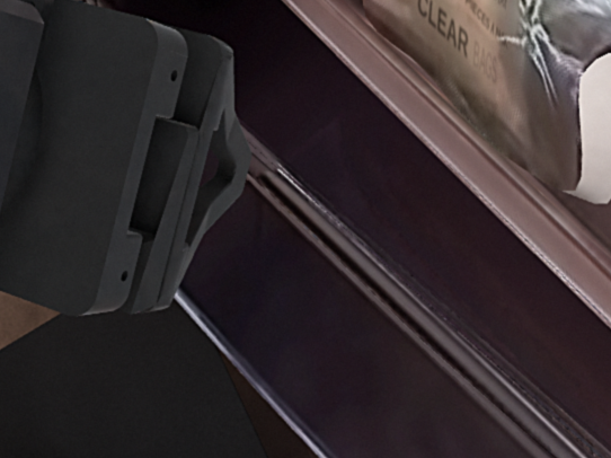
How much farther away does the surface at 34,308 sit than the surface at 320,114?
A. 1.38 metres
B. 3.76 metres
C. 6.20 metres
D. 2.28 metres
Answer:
A.
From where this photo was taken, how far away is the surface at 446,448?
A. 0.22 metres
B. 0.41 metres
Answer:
B.
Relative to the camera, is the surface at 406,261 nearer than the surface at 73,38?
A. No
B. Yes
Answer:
A.
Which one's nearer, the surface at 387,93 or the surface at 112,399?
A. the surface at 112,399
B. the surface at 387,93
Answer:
B.
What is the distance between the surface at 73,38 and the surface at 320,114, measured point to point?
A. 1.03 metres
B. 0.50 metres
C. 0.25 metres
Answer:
C.
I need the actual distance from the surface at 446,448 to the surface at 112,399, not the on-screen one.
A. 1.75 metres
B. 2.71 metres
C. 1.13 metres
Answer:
C.
